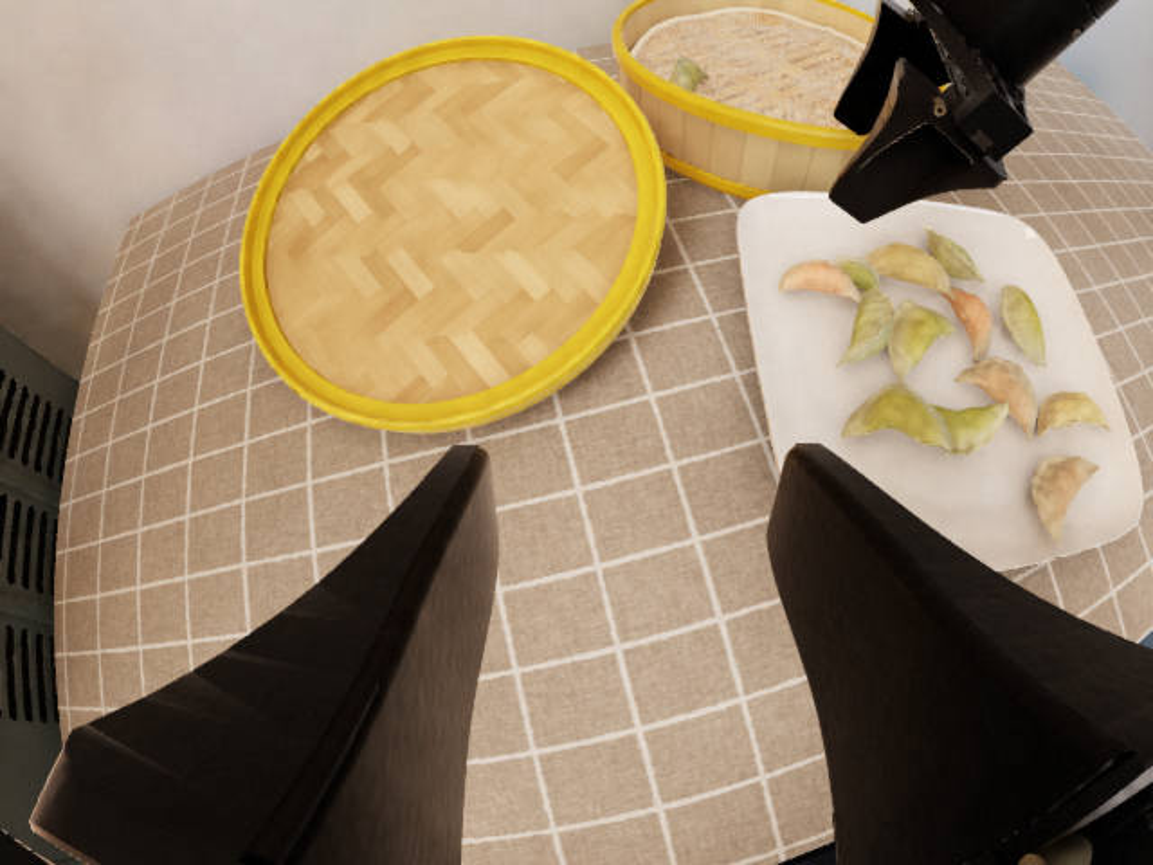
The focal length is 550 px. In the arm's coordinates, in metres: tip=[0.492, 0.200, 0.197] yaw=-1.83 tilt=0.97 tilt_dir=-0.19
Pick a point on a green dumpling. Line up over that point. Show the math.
Green dumpling: pixel (941, 253)
Where the gripper would land: (634, 604)
Offset right in the image ≈ 0.208 m
Offset up in the image ≈ 0.194 m
Image right, in the arm's axes = (cos(yaw), sin(yaw)) = (cos(-1.83), sin(-1.83)) = (-0.256, -0.967)
Image up, in the arm's axes = (-sin(yaw), cos(yaw)) = (0.967, -0.256)
Move = offset right * image right + offset up * image up = 0.208 * (-0.256, -0.967) + 0.194 * (0.967, -0.256) = (0.134, -0.251) m
New position = tip + move = (0.492, 0.200) + (0.134, -0.251) = (0.626, -0.051) m
Length of the move = sqrt(0.134^2 + (-0.251)^2) = 0.285 m
Lined up to begin with (within 0.02 m)? 0.285 >= 0.02, so no
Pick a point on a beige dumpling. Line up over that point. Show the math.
Beige dumpling: pixel (1053, 503)
Where the gripper would land: (634, 604)
Offset right in the image ≈ 0.225 m
Offset up in the image ≈ 0.025 m
Image right, in the arm's axes = (cos(yaw), sin(yaw)) = (cos(-1.83), sin(-1.83)) = (-0.256, -0.967)
Image up, in the arm's axes = (-sin(yaw), cos(yaw)) = (0.967, -0.256)
Move = offset right * image right + offset up * image up = 0.225 * (-0.256, -0.967) + 0.025 * (0.967, -0.256) = (-0.033, -0.224) m
New position = tip + move = (0.492, 0.200) + (-0.033, -0.224) = (0.459, -0.024) m
Length of the move = sqrt((-0.033)^2 + (-0.224)^2) = 0.226 m
Lined up to begin with (within 0.02 m)? 0.226 >= 0.02, so no
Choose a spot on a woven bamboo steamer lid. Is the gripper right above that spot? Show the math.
Woven bamboo steamer lid: pixel (501, 163)
Where the gripper would land: (634, 604)
Offset right in the image ≈ -0.066 m
Offset up in the image ≈ 0.238 m
Image right, in the arm's axes = (cos(yaw), sin(yaw)) = (cos(-1.83), sin(-1.83)) = (-0.256, -0.967)
Image up, in the arm's axes = (-sin(yaw), cos(yaw)) = (0.967, -0.256)
Move = offset right * image right + offset up * image up = -0.066 * (-0.256, -0.967) + 0.238 * (0.967, -0.256) = (0.247, 0.003) m
New position = tip + move = (0.492, 0.200) + (0.247, 0.003) = (0.739, 0.203) m
Length of the move = sqrt(0.247^2 + 0.003^2) = 0.247 m
Lined up (within 0.02 m)? 0.247 >= 0.02, so no
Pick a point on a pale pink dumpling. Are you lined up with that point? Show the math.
Pale pink dumpling: pixel (842, 282)
Where the gripper would land: (634, 604)
Offset right in the image ≈ 0.122 m
Offset up in the image ≈ 0.159 m
Image right, in the arm's axes = (cos(yaw), sin(yaw)) = (cos(-1.83), sin(-1.83)) = (-0.256, -0.967)
Image up, in the arm's axes = (-sin(yaw), cos(yaw)) = (0.967, -0.256)
Move = offset right * image right + offset up * image up = 0.122 * (-0.256, -0.967) + 0.159 * (0.967, -0.256) = (0.123, -0.159) m
New position = tip + move = (0.492, 0.200) + (0.123, -0.159) = (0.615, 0.041) m
Length of the move = sqrt(0.123^2 + (-0.159)^2) = 0.201 m
Lined up (within 0.02 m)? 0.201 >= 0.02, so no
